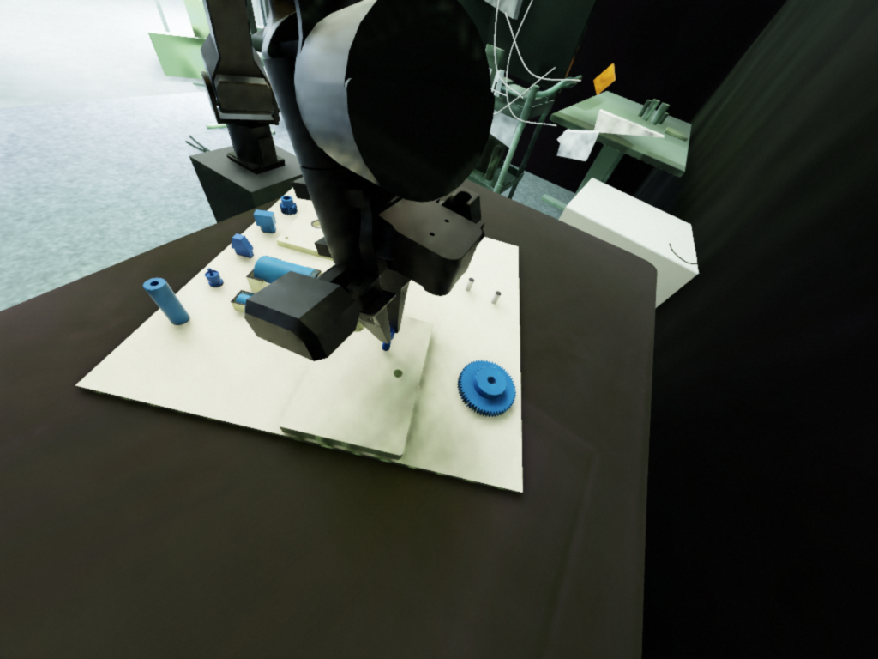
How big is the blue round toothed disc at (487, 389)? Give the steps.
Real span ≈ 6.1 cm
Endpoints: (464, 366), (507, 409)
Apparent span = √((507 − 464)² + (409 − 366)²) = 61 px
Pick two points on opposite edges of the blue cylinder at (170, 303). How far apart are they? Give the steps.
Real span ≈ 5.0 cm
Endpoints: (150, 278), (185, 323)
Apparent span = √((185 − 150)² + (323 − 278)²) = 57 px
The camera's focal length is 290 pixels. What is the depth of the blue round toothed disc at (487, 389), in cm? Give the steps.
Depth = focal length × real span ÷ apparent span = 290 × 6.1 ÷ 61 = 29.0 cm
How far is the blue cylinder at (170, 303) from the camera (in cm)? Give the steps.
Depth = focal length × real span ÷ apparent span = 290 × 5.0 ÷ 57 = 25.4 cm
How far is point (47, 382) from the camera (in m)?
0.24
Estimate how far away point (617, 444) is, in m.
0.32
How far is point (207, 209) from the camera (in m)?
1.54
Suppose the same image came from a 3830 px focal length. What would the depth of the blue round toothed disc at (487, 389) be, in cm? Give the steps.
Depth = focal length × real span ÷ apparent span = 3830 × 6.1 ÷ 61 = 383.0 cm
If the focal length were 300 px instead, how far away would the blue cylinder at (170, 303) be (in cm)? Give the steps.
Depth = focal length × real span ÷ apparent span = 300 × 5.0 ÷ 57 = 26.3 cm
